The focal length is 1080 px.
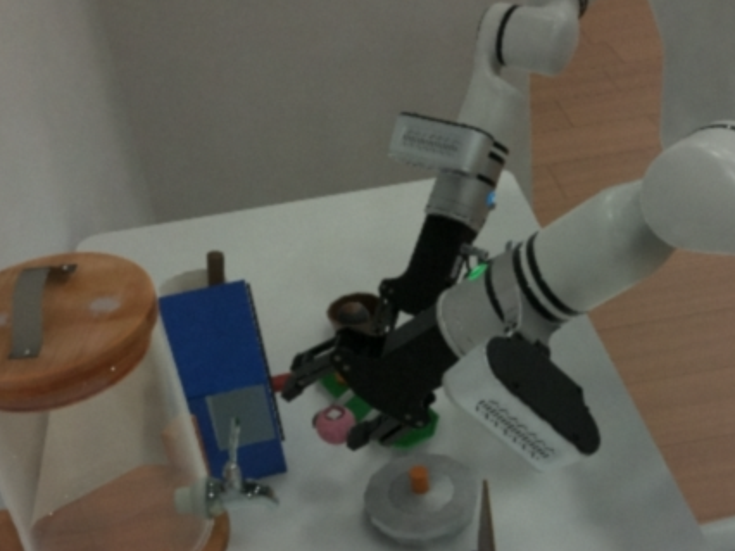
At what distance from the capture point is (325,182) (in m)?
2.278

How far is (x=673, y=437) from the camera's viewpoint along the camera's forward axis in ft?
6.832

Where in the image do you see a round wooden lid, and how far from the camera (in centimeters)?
[83, 323], 72.0 centimeters

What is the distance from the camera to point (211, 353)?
102.5cm

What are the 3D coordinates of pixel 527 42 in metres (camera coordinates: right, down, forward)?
(0.149, -0.216, 1.022)

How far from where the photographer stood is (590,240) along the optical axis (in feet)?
2.013

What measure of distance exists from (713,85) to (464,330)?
31.9 cm

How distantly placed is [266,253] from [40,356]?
2.335 feet

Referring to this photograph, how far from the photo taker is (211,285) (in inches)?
46.23

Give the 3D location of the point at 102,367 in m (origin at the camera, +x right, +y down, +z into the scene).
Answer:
(-0.170, 0.059, 0.694)

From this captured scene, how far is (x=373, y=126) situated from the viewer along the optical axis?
87.62 inches

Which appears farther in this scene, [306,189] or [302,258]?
[306,189]

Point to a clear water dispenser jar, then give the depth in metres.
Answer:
(88, 510), 0.739 metres

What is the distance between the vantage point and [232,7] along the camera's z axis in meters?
2.065

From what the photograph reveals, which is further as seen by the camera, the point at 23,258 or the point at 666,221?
the point at 23,258

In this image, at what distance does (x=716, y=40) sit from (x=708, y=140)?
0.966ft

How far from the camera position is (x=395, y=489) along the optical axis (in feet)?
3.186

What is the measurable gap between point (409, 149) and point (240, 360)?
0.819 ft

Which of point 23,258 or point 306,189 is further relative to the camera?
point 306,189
